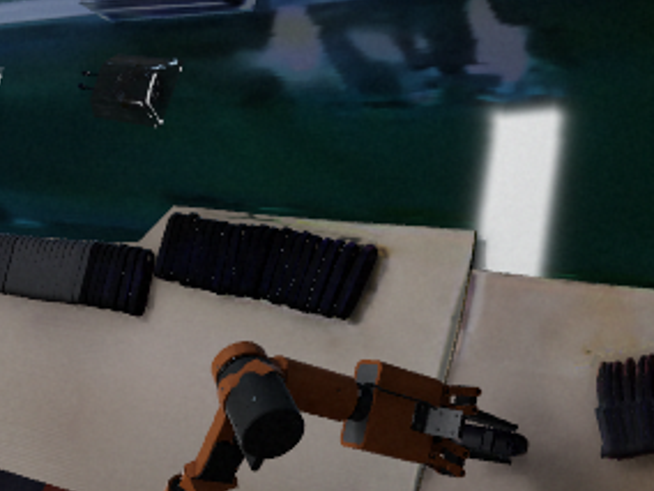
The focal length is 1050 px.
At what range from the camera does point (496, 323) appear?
1.195 meters

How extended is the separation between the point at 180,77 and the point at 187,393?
21.05 inches

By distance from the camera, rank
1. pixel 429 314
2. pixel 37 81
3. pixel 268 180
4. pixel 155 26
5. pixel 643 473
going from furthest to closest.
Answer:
pixel 37 81 > pixel 155 26 > pixel 268 180 > pixel 429 314 > pixel 643 473

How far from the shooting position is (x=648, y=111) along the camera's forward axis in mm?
1170

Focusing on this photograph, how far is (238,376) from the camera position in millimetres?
869

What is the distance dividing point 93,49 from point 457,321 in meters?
0.969

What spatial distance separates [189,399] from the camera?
4.777ft

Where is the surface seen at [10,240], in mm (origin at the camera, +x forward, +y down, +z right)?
(1789, -6, -523)

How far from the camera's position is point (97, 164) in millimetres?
1779

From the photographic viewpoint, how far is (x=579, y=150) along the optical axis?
121.1 cm

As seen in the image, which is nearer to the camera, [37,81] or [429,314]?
[429,314]

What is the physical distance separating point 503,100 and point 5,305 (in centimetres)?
94.0

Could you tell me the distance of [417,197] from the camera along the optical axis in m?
1.338

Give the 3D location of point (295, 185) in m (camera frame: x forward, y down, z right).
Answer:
(1.480, -0.083, -0.042)

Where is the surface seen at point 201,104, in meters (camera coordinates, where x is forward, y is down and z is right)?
(1.660, -0.216, -0.193)

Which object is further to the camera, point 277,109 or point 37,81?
point 37,81

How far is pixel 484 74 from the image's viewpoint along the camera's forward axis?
1.331 metres

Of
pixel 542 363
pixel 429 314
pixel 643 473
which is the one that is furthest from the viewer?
pixel 429 314

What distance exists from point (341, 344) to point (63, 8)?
993 millimetres

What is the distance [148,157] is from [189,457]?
1.696 ft

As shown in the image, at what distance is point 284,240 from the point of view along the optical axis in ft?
4.610

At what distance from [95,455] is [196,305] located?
0.270 meters

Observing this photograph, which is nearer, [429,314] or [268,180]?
[429,314]
